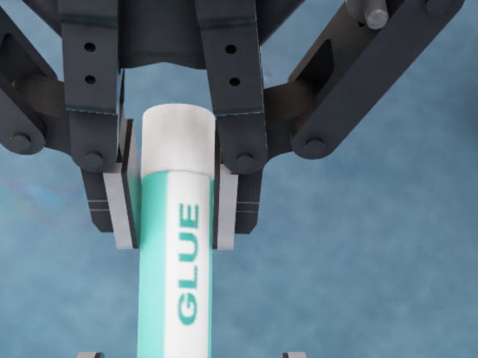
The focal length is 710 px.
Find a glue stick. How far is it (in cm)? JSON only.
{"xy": [180, 312], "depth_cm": 21.5}
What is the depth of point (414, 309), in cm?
38.5
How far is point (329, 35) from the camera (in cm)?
18.1
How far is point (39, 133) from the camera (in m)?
0.182
